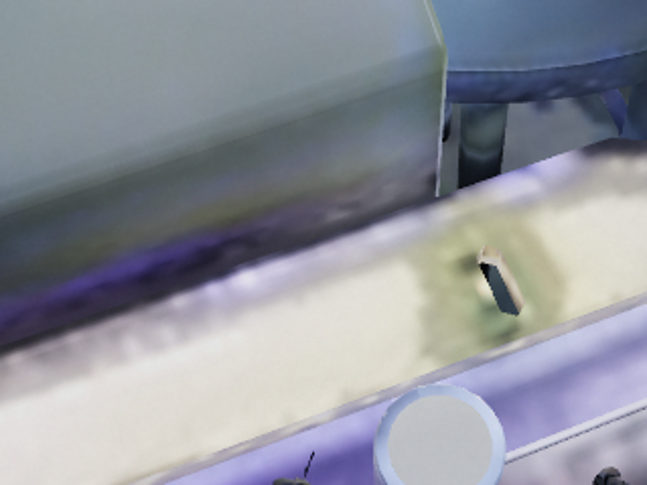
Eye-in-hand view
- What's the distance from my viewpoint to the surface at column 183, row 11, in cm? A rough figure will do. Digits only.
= 14
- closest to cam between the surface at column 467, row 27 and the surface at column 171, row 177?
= surface at column 171, row 177
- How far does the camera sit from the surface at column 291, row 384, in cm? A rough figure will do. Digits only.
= 14
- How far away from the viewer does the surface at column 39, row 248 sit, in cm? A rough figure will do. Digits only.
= 15
